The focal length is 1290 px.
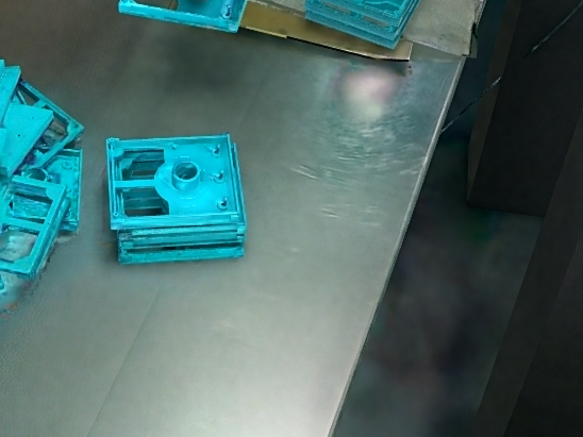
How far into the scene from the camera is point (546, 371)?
1460 mm

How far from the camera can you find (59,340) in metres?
1.113

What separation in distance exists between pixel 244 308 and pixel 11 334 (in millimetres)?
205

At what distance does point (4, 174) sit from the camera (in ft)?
3.776

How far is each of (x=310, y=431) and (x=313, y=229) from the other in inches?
8.22

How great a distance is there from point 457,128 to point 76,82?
3.796ft

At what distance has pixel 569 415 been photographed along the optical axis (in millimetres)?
1523

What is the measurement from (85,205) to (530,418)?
622 mm

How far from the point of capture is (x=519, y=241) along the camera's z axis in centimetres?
218.6

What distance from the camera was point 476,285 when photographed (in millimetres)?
2124

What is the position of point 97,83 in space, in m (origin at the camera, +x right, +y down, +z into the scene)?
(-0.198, -0.138, 1.304)

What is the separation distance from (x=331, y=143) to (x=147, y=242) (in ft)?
0.748

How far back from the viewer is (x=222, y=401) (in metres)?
1.089

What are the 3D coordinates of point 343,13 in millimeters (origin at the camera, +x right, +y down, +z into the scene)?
(53, -210, 1315)

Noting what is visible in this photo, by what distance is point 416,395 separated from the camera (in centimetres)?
198.9

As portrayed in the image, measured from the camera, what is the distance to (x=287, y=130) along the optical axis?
1282 mm

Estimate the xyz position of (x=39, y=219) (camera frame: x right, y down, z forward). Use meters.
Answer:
(-0.229, 0.002, 1.166)

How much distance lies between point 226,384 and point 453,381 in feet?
3.160
